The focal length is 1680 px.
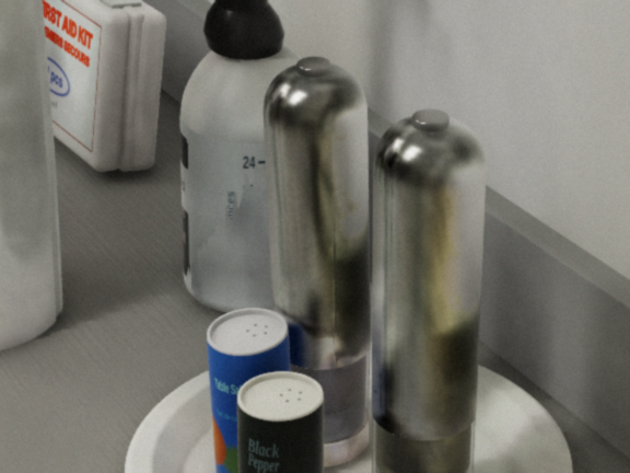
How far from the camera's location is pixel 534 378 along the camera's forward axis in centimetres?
95.4

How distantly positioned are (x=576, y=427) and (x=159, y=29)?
0.43 m

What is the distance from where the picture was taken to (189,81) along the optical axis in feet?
3.28

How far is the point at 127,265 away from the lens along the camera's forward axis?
1.09 m

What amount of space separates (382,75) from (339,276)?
0.27 metres

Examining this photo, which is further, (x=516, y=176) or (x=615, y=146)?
(x=516, y=176)

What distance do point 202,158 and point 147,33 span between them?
20.3cm

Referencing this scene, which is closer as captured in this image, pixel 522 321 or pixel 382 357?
pixel 382 357

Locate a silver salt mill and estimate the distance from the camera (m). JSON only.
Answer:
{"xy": [305, 288], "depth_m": 0.839}

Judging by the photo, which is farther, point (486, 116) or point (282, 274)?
point (486, 116)

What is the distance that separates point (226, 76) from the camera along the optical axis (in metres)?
0.98

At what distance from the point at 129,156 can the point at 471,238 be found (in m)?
0.48

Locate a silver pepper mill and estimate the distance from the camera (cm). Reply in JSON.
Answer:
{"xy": [431, 184], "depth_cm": 73.9}

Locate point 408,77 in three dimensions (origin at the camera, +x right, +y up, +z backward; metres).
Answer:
(0.058, 0.099, -1.042)

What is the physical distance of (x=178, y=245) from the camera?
3.649 ft

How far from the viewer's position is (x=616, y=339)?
0.88 meters

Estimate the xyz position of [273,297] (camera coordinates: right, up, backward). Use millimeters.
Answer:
(-21, -31, -859)

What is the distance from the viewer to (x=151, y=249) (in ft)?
3.64

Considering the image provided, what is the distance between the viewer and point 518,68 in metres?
0.93
